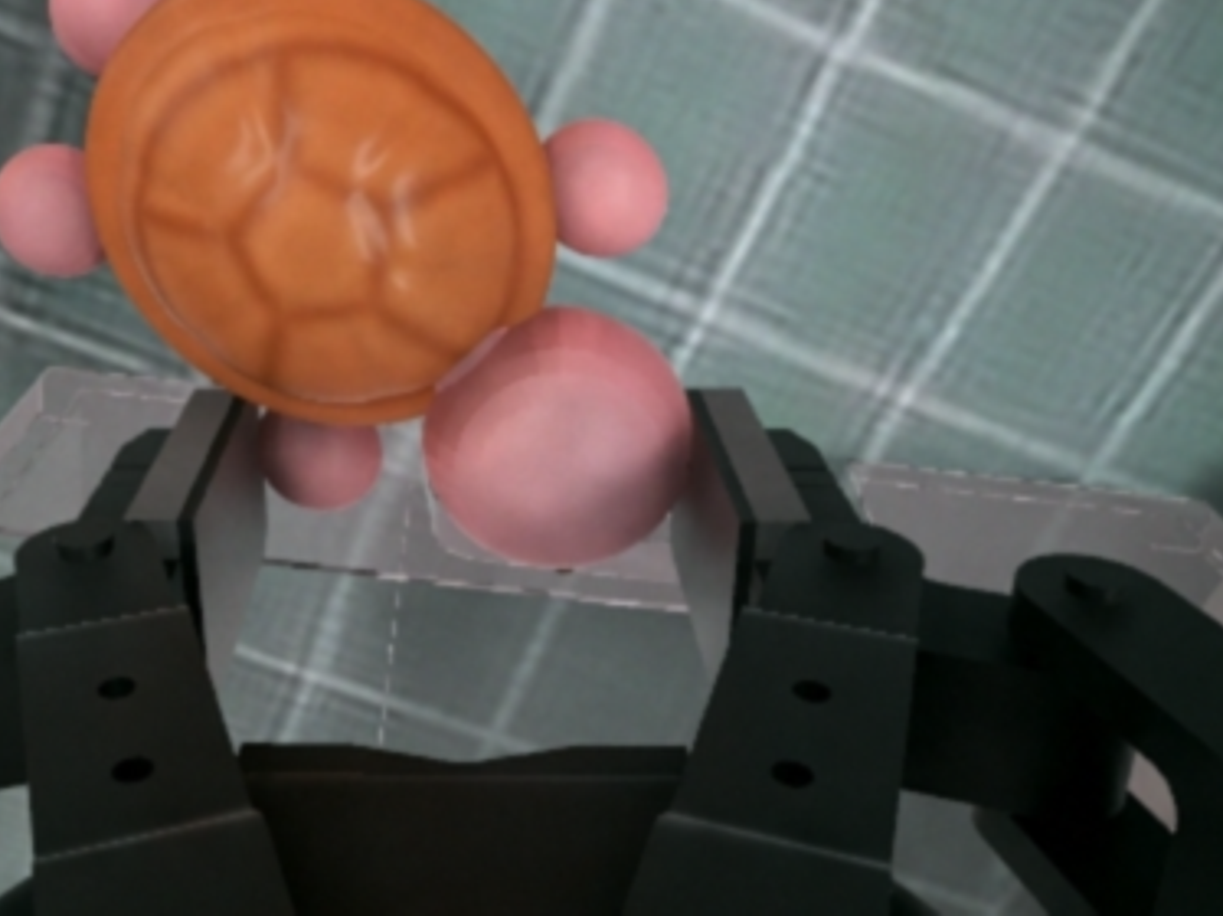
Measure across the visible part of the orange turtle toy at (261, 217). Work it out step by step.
Actual size ≈ 6.8 cm
Opposite edges: (30, 149), (633, 327)
Size in the image = √((633 - 30)² + (327 - 149)²) = 629 px
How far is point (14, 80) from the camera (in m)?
0.21
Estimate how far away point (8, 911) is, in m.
0.08
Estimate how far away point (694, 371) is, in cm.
23.0
